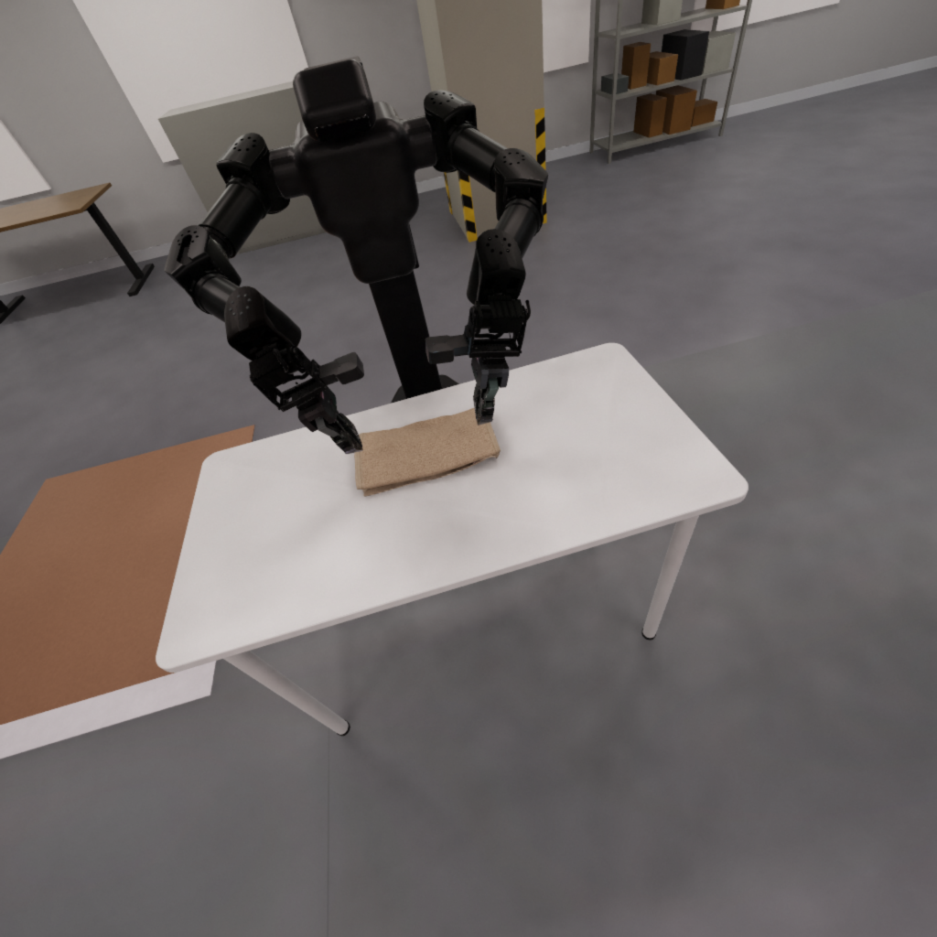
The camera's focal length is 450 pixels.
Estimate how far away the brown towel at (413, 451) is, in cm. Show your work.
Actual size ~ 33.4 cm
Edges: (355, 466), (494, 432)
Apparent size = sqrt((494 - 355)**2 + (466 - 432)**2) = 143 px
Distance = focal length * actual size / apparent size = 450 * 33.4 / 143 = 105.1 cm
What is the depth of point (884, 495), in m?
1.711
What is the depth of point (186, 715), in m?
1.555
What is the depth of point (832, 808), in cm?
115.6
